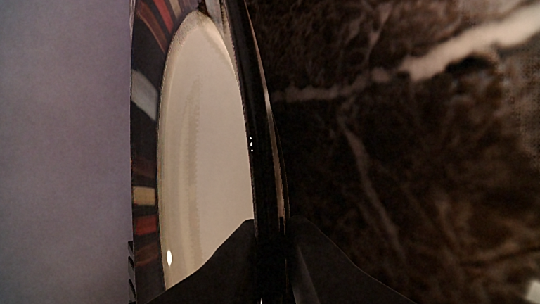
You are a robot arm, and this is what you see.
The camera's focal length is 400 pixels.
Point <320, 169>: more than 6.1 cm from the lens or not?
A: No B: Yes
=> B: Yes
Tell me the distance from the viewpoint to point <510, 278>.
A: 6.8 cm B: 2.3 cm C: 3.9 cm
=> A: 6.8 cm
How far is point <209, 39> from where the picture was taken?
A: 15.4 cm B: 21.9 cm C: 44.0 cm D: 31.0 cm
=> A: 15.4 cm
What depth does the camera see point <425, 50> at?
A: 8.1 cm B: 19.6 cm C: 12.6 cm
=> A: 8.1 cm
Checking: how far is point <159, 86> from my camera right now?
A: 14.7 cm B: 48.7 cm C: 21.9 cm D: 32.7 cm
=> C: 21.9 cm
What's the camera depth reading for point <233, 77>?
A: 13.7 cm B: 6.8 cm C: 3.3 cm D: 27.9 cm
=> A: 13.7 cm
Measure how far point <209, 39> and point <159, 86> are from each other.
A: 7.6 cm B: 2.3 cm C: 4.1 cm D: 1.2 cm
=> A: 7.6 cm
